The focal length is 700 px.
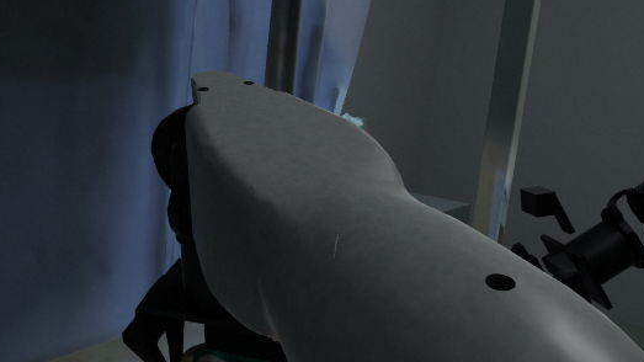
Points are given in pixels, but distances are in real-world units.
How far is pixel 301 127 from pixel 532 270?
16.4cm

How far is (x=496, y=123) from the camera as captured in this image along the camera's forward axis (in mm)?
951

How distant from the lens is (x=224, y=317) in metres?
0.495

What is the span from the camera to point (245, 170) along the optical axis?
331 mm

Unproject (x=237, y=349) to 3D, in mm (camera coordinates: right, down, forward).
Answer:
(-60, 119, 501)

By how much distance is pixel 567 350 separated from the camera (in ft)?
0.689

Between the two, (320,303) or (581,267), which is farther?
(581,267)

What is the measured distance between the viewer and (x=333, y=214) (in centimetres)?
29.8

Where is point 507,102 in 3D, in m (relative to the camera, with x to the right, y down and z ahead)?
(0.252, -0.106, 0.942)

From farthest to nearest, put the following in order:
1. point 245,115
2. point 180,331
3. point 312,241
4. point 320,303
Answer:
1. point 180,331
2. point 245,115
3. point 312,241
4. point 320,303

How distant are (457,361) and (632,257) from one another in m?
0.588

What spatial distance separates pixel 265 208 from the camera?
0.315 metres

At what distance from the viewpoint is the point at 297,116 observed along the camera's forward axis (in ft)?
1.280

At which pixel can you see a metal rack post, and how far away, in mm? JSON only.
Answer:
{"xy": [520, 6], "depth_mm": 927}

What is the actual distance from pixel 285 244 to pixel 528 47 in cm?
72.4

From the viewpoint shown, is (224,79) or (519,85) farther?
(519,85)

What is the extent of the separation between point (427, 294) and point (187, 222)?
275 mm

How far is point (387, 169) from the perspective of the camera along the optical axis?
346 mm
